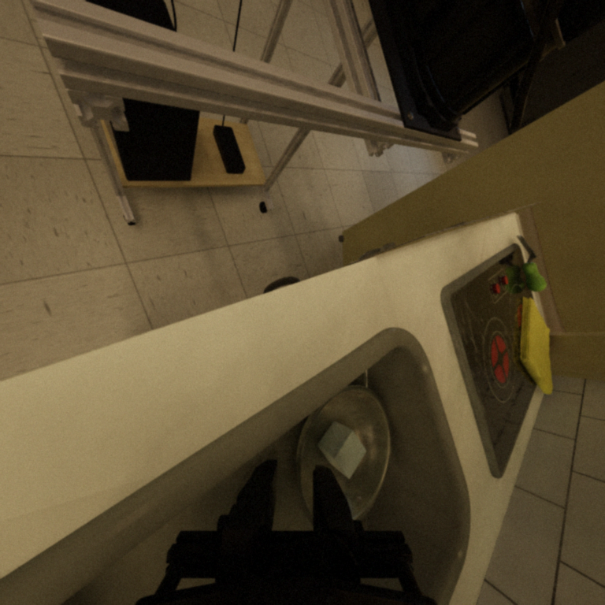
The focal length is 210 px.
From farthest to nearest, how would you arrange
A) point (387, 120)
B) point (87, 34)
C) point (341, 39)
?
point (341, 39) → point (387, 120) → point (87, 34)

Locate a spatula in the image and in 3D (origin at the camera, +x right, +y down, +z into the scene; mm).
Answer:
(533, 276), at (337, -37, 306)

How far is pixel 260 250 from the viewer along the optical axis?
84.0 cm

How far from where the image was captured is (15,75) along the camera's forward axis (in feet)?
1.760

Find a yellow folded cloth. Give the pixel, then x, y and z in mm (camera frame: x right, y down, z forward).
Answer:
(540,355), at (332, 74, 294)

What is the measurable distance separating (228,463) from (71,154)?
35.86 inches

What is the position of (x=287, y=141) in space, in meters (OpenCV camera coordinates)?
(-0.071, -0.746, 0.973)

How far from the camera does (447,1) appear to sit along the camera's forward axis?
0.185 metres

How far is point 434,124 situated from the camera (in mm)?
229

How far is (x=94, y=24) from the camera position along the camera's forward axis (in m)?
0.087

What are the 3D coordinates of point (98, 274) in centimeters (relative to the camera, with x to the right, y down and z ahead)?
(-55.9, -7.7, 57.8)

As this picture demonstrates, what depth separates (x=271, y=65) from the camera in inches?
5.05

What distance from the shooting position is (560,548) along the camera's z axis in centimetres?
17.5

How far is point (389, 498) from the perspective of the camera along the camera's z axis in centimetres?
19.2

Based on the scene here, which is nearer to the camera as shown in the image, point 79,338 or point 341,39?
point 341,39

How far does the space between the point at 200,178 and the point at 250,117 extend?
659 mm

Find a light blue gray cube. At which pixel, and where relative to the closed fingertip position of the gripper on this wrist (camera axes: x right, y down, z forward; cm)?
(335,443), offset (3.1, 0.0, 3.4)

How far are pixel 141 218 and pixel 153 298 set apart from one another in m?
0.247

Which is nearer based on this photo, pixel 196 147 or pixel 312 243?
pixel 196 147

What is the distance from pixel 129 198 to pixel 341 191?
926mm
